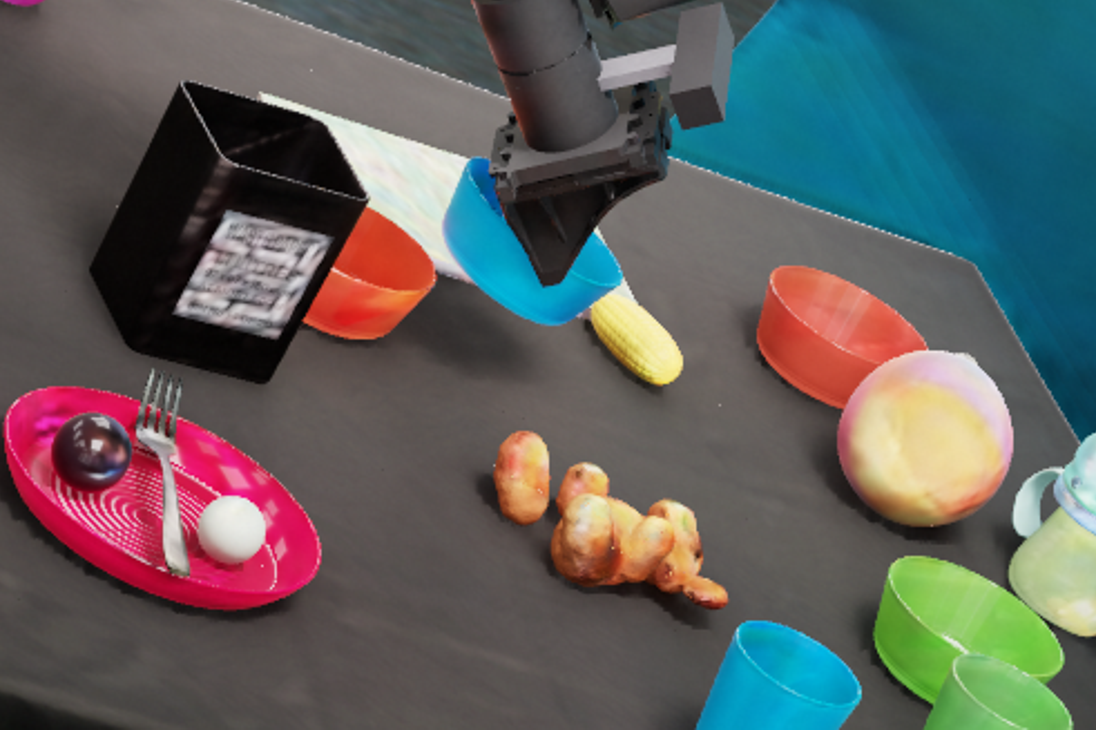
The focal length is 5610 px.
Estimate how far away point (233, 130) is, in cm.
323.9
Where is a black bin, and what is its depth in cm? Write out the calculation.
Position in the image: (253, 184)
Edge pixels: (167, 359), (290, 109)
Size in pixels = √((290 − 167)² + (359 − 109)²) = 279 px
True size ≈ 16.8 cm
Depth = focal length × true size / size in pixels = 5610 × 16.8 / 279 = 337.8 cm
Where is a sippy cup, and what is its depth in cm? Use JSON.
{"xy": [1074, 579], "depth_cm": 344.4}
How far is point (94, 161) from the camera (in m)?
3.39
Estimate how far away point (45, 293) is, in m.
3.19
